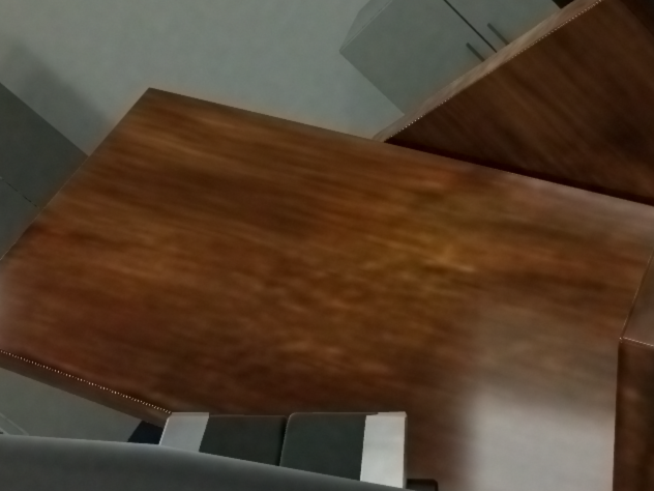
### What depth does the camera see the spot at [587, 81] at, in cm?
35.3 centimeters

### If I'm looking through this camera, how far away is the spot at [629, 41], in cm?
33.2 centimeters

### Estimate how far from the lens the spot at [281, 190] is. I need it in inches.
16.2 inches

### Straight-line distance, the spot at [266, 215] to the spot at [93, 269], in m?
0.068 meters

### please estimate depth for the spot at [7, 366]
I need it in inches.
15.3 inches

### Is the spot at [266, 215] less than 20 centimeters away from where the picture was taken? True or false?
false

